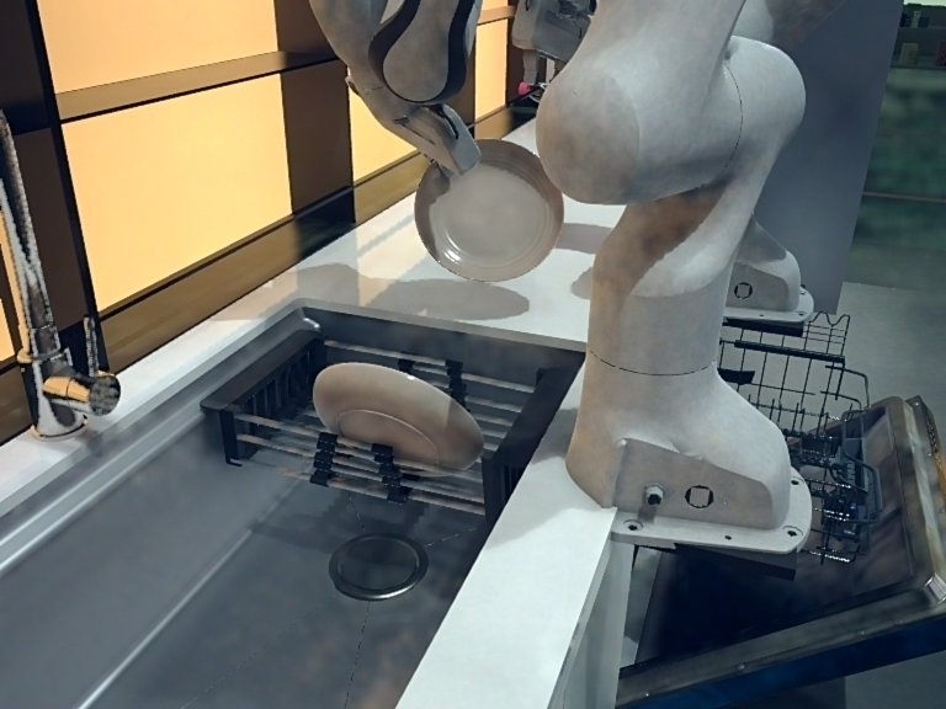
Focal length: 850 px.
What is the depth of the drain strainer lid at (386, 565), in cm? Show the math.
True size ≈ 8.8 cm
Edges: (341, 565), (416, 565)
Apparent size = 416 - 341 = 75 px
Distance from the camera = focal length * true size / apparent size = 850 * 8.8 / 75 = 99.7 cm
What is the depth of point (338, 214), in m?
1.448
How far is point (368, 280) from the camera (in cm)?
120.6
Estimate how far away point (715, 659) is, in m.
1.225
